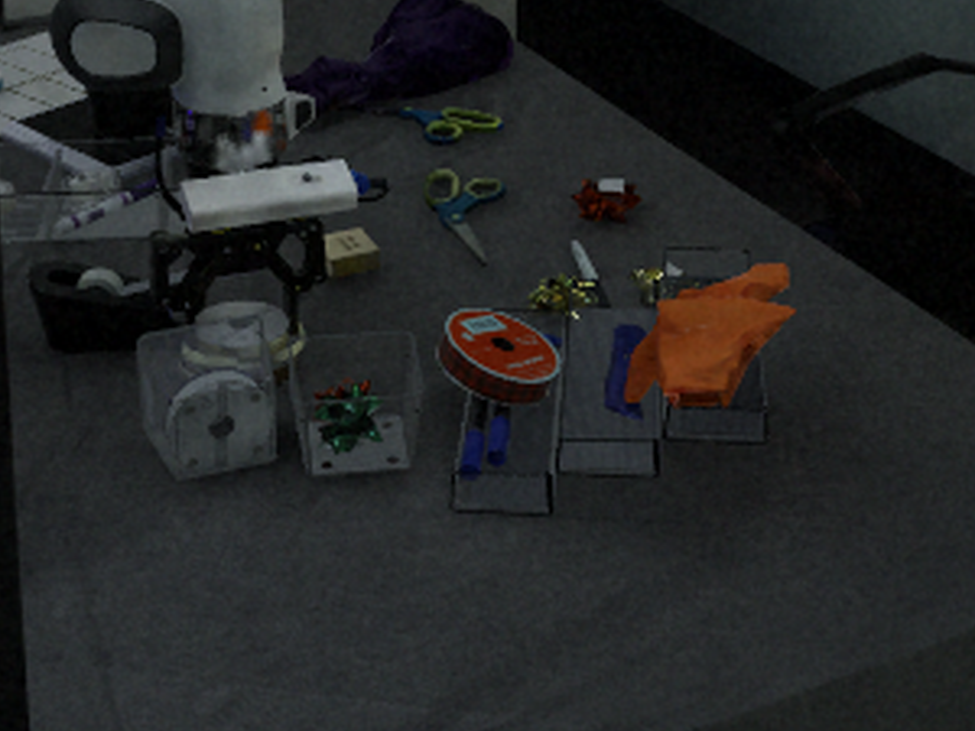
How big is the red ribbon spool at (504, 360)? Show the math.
Physical span ≈ 9.5 cm
Edges: (442, 334), (551, 381)
Span in the image = √((551 − 442)² + (381 − 334)²) = 119 px
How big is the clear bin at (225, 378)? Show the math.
Physical span ≈ 11.4 cm
Edges: (194, 325), (223, 470)
Span in the image = √((223 − 194)² + (470 − 325)²) = 148 px
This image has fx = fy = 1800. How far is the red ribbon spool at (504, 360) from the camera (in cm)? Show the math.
Distance from the camera = focal length × physical span ÷ span in the image = 1800 × 9.5 ÷ 119 = 143.7 cm
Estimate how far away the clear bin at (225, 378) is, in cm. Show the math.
Distance from the camera = focal length × physical span ÷ span in the image = 1800 × 11.4 ÷ 148 = 138.6 cm
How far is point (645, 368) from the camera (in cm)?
136.0
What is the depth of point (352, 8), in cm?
237.8
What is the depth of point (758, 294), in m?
1.40
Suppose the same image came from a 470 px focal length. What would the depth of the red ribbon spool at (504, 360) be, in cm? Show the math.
Distance from the camera = focal length × physical span ÷ span in the image = 470 × 9.5 ÷ 119 = 37.5 cm
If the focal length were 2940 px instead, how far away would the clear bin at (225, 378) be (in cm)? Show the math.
Distance from the camera = focal length × physical span ÷ span in the image = 2940 × 11.4 ÷ 148 = 226.5 cm
